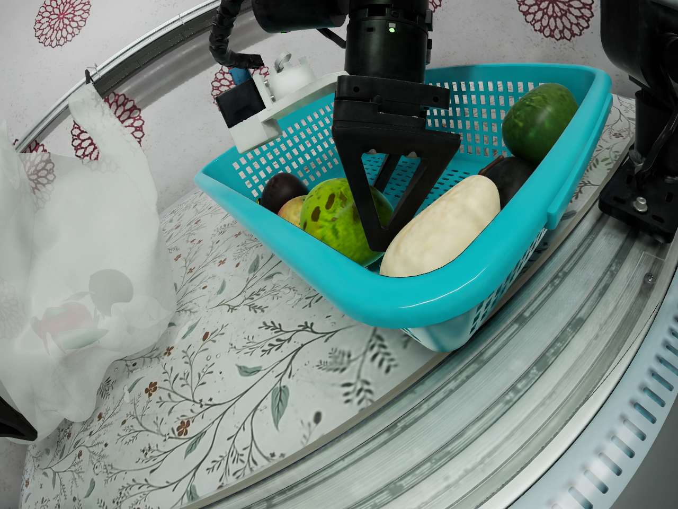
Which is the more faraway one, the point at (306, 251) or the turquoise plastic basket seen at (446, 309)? The point at (306, 251)
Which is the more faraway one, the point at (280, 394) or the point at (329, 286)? The point at (280, 394)
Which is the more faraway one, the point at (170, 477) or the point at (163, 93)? The point at (163, 93)
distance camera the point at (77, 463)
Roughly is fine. 0.20 m
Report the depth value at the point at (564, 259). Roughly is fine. 0.18 m
